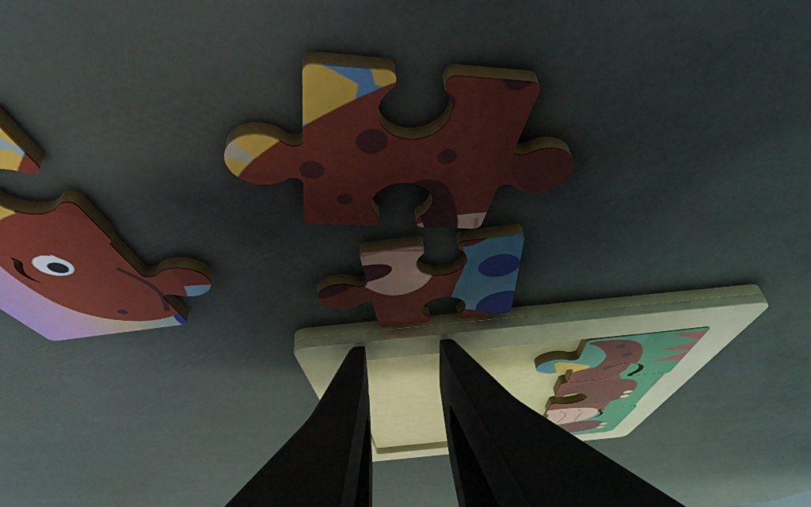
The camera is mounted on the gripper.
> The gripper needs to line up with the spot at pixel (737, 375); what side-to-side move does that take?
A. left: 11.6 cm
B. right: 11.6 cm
B
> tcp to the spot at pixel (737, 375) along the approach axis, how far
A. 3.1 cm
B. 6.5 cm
A
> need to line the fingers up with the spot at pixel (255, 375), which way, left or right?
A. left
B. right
A
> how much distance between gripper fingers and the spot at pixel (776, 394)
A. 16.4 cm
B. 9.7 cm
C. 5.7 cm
A
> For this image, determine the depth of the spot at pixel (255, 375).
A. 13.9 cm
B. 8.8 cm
A
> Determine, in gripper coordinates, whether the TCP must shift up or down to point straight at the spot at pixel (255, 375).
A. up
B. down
B
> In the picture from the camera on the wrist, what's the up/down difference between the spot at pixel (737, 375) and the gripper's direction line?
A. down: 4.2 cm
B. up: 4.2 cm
A
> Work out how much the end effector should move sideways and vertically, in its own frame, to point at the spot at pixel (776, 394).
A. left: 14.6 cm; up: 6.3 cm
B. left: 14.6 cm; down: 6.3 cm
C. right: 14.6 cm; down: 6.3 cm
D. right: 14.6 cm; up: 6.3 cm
C
